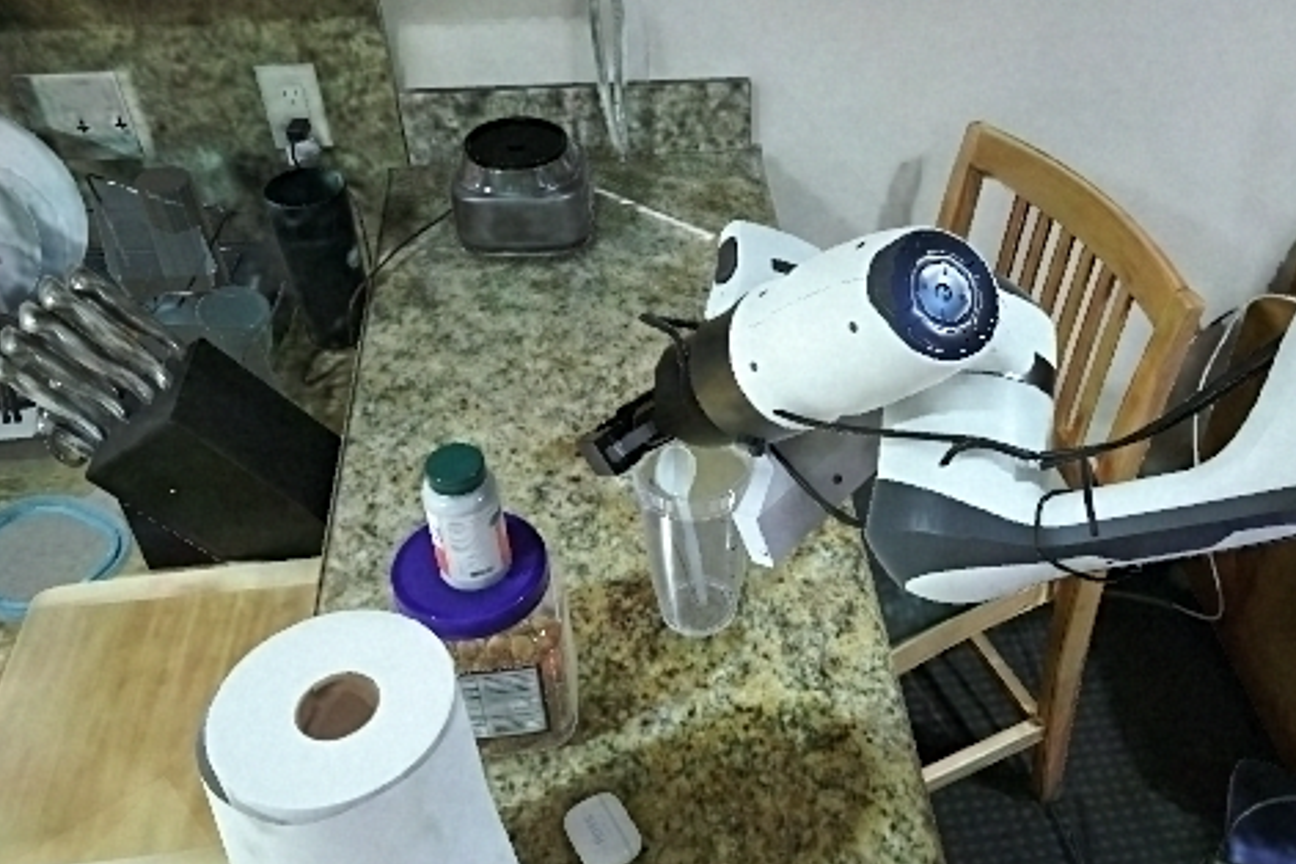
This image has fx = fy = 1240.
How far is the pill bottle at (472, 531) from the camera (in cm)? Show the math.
Actual size ≈ 5.1 cm
Endpoints: (432, 540), (506, 524)
Size in pixels = √((506 - 432)² + (540 - 524)²) = 76 px
Distance = focal length × actual size / size in pixels = 1240 × 5.1 / 76 = 83.2 cm
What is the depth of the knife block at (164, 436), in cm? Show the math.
Actual size ≈ 16.7 cm
Endpoints: (118, 500), (225, 354)
Size in pixels = √((225 - 118)² + (500 - 354)²) = 181 px
Distance = focal length × actual size / size in pixels = 1240 × 16.7 / 181 = 114.4 cm
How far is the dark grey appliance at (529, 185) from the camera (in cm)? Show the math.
Actual size ≈ 17.1 cm
Endpoints: (448, 185), (594, 185)
Size in pixels = 594 - 448 = 146 px
Distance = focal length × actual size / size in pixels = 1240 × 17.1 / 146 = 145.2 cm
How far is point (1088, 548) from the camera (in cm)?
62.6
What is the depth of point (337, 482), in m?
1.212
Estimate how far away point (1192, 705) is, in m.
2.244
